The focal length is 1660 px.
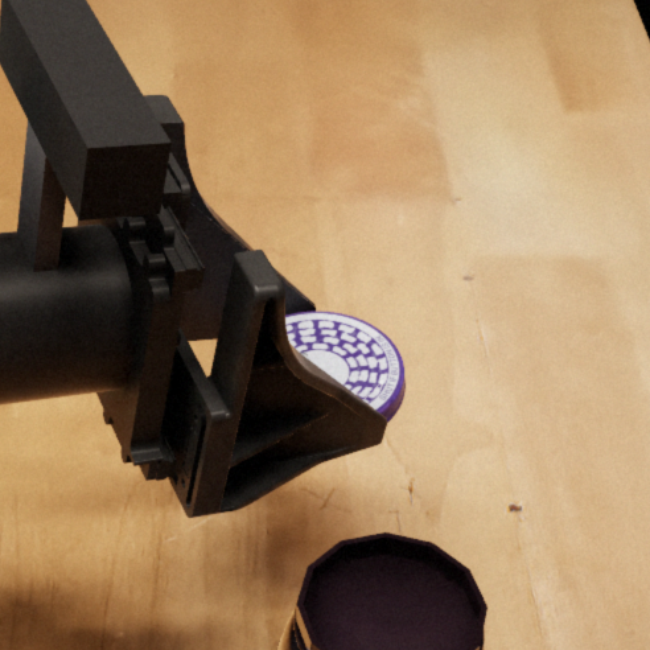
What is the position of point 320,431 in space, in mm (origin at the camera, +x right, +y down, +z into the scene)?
(-2, 38, 595)

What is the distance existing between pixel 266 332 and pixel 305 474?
8.29 inches

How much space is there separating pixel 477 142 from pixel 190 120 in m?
0.163

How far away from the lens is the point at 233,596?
69.3 cm

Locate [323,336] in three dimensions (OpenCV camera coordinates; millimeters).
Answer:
(-1, 4, 645)

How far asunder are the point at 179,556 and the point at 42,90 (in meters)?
0.268

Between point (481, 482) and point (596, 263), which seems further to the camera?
point (596, 263)

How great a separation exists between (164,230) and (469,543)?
0.859 feet

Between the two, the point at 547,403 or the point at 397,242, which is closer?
the point at 547,403

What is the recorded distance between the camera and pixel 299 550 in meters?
0.714

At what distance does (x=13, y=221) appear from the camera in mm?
865

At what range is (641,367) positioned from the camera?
2.686 ft

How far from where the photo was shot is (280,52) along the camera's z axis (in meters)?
1.003

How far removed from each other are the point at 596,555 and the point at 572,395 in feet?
0.328

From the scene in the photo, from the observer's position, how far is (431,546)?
0.543 meters

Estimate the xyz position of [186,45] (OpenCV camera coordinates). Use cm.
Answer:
(-8.3, -16.7, 100.1)

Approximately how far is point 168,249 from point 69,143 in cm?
6.0

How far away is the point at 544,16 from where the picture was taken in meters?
1.058

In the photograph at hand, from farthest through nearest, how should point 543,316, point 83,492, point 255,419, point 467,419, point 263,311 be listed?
1. point 543,316
2. point 467,419
3. point 83,492
4. point 255,419
5. point 263,311

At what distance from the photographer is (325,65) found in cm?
99.7

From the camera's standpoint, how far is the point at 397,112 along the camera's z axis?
966 millimetres

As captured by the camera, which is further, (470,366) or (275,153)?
(275,153)

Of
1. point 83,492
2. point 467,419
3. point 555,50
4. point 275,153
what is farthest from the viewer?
point 555,50
